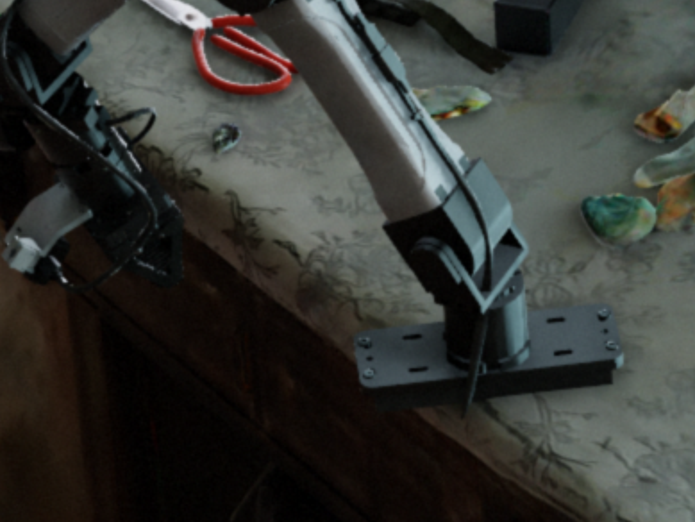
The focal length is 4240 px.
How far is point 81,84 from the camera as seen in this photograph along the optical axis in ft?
10.73

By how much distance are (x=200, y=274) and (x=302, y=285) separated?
0.693 ft

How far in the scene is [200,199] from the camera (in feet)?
11.36

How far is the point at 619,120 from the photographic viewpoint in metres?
3.49

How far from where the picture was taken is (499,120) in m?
3.50

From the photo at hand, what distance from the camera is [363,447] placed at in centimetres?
343.3

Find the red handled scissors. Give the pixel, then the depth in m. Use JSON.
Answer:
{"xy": [188, 20], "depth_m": 3.633}

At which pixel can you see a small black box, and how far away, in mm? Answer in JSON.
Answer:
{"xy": [545, 15], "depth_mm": 3537}

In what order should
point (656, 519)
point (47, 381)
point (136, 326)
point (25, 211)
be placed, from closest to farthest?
point (656, 519) → point (25, 211) → point (136, 326) → point (47, 381)

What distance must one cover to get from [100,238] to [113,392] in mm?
532

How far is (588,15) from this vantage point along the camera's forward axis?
3.61 m

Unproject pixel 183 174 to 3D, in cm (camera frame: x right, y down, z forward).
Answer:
(-13.5, -7.1, 348.2)

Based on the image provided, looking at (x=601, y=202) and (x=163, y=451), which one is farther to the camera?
(x=163, y=451)

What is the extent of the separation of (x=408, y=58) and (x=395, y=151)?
18.68 inches

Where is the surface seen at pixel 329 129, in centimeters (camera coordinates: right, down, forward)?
(-1.5, -10.9, 350.6)

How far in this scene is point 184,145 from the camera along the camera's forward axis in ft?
11.49

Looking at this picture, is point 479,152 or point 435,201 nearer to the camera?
point 435,201

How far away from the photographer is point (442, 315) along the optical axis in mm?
3297

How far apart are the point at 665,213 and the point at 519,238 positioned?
0.714 feet
